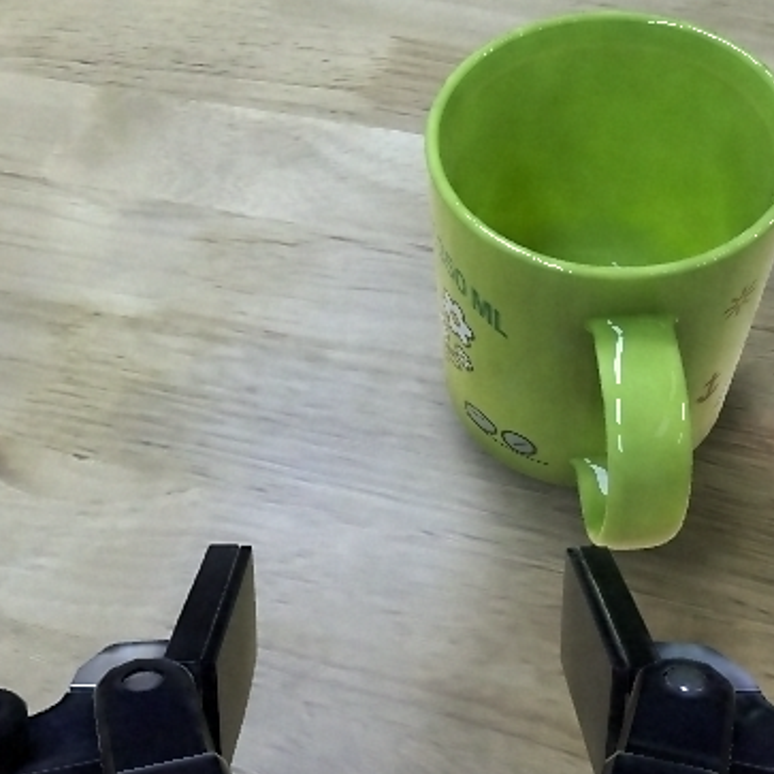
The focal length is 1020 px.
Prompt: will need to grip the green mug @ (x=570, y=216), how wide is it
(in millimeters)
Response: ~81 mm

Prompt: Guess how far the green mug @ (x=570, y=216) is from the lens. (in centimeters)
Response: ~31.0 cm

